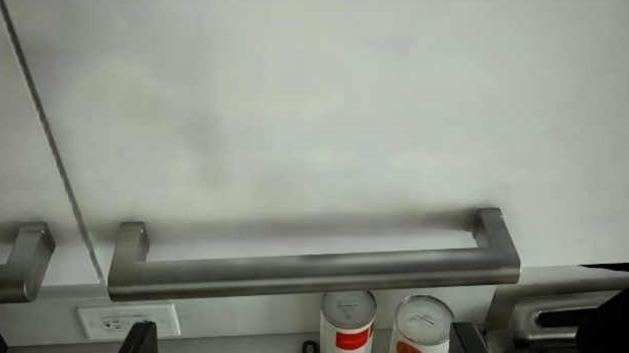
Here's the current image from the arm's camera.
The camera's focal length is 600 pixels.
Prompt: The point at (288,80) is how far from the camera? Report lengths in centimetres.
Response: 22.4

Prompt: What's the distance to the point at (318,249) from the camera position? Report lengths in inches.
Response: 11.3

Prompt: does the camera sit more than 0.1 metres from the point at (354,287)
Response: Yes

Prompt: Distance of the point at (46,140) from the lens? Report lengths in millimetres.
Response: 236

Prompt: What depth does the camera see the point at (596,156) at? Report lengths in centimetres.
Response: 26.0

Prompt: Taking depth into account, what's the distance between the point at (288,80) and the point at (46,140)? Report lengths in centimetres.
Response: 9.9

